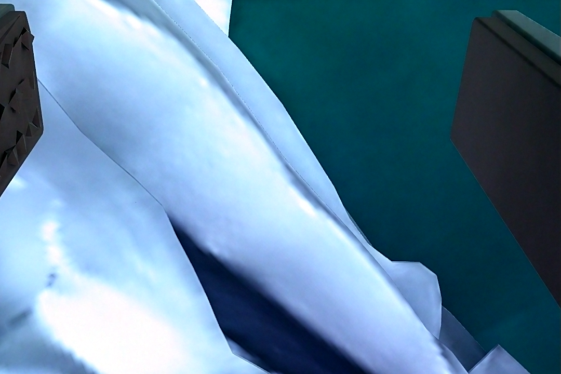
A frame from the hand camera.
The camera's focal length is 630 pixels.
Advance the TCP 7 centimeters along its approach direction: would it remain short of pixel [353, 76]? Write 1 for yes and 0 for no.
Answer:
1
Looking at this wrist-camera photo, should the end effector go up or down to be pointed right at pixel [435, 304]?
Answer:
Down, as the camera sees it.
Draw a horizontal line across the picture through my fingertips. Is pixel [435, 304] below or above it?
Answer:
In the picture, pixel [435, 304] is below the fingertips.
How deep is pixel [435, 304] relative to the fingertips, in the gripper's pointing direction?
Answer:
About 8.2 centimeters along the axis.
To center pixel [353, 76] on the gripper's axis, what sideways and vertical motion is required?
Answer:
Move the gripper 4.4 centimeters right and 5.7 centimeters down.
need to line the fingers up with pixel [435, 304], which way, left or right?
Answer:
Going by the photo, right.
